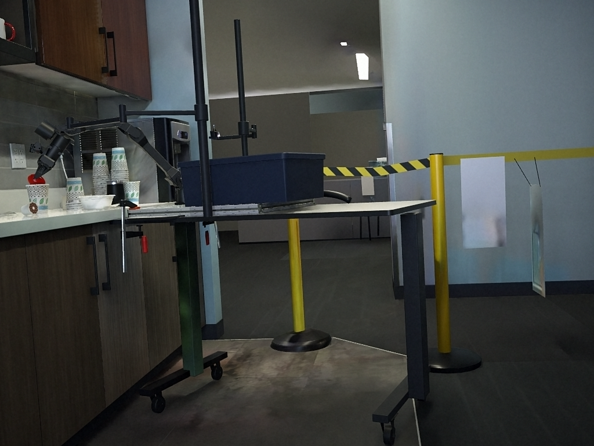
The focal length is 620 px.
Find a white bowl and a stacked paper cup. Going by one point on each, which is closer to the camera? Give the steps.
White bowl: pixel (97, 201), depth ≈ 259.1 cm
Stacked paper cup: pixel (118, 158), depth ≈ 315.4 cm
Depths: 259.1 < 315.4
Closer to the camera: white bowl
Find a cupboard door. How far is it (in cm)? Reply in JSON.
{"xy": [55, 290], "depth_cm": 206.9}
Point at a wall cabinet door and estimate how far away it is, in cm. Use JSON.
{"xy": [77, 40], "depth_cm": 279.5}
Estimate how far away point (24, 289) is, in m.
1.89
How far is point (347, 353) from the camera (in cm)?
331.5
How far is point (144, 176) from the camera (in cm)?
324.6
